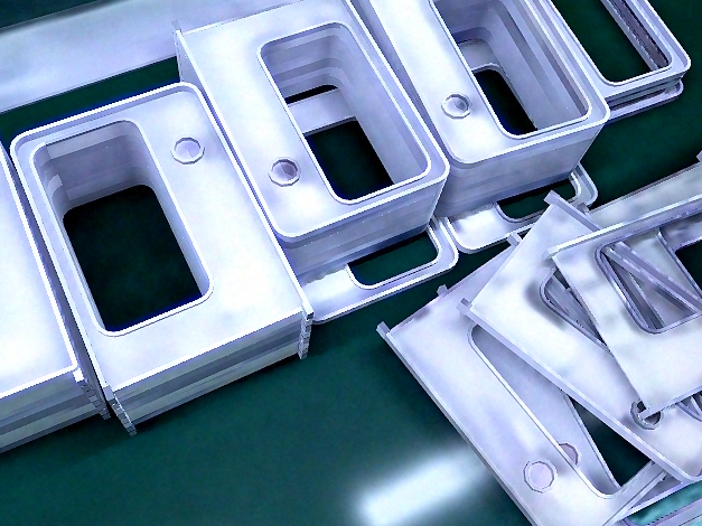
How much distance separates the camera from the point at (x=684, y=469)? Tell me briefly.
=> 26.1 cm.
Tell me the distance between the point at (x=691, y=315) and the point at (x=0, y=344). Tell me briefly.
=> They're about 24.0 cm apart.
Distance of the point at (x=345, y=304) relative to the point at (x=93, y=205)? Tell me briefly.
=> About 10.5 cm.
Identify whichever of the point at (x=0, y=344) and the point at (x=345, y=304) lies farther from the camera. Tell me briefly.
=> Farther: the point at (x=345, y=304)
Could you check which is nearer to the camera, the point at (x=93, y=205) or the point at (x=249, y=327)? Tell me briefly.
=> The point at (x=249, y=327) is the nearer one.
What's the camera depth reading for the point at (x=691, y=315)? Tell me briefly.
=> The depth is 29.3 cm.
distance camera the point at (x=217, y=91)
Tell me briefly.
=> I'd estimate 28.1 cm.
